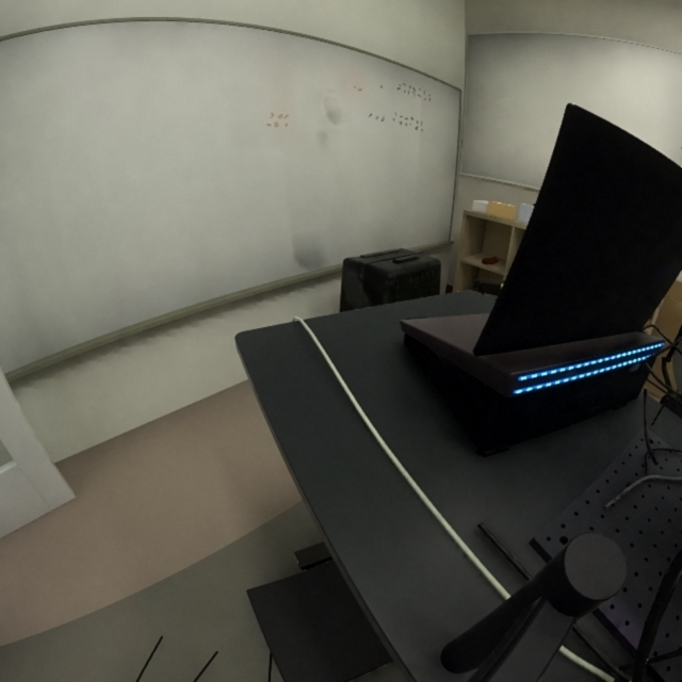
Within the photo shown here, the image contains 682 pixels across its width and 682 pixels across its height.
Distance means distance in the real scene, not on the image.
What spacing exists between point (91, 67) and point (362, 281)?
146.2 centimetres

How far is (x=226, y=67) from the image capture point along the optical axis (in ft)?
3.457

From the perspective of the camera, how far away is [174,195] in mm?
1178

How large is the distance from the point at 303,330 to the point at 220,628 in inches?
35.99

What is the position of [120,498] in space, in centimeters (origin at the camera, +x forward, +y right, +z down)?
(108.6, -87.7, 62.7)

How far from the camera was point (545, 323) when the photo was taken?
1.056 ft

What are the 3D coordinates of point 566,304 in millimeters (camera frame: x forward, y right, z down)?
(306, 235, -38)

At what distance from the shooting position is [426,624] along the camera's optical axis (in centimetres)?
20.7

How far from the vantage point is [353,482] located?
345 millimetres

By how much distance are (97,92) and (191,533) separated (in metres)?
1.612

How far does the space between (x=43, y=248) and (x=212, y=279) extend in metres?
0.756

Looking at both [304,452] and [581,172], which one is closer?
[581,172]

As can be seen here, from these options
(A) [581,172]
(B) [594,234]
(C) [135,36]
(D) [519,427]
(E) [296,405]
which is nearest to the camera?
(A) [581,172]

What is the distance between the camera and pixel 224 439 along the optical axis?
4.697 feet

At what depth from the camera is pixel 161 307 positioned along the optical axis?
4.360 feet

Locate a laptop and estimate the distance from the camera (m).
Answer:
[626,266], 0.283 m

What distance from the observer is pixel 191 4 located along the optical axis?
2.668ft
